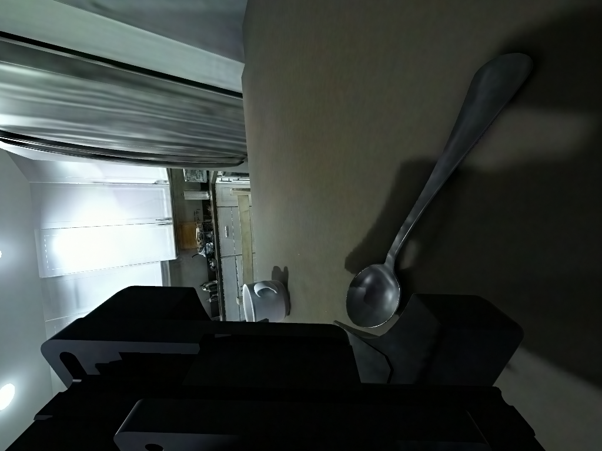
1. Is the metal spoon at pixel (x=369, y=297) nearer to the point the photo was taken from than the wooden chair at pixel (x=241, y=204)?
yes
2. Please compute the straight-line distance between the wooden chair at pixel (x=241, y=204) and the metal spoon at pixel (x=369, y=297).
roughly 66.4 centimeters
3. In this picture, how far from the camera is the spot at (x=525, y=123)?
roughly 8.9 centimeters
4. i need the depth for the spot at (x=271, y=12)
roughly 33.1 centimeters
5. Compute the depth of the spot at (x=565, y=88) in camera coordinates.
roughly 7.9 centimeters
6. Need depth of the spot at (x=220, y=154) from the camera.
roughly 100.0 centimeters
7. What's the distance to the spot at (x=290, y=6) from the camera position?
roughly 27.1 centimeters
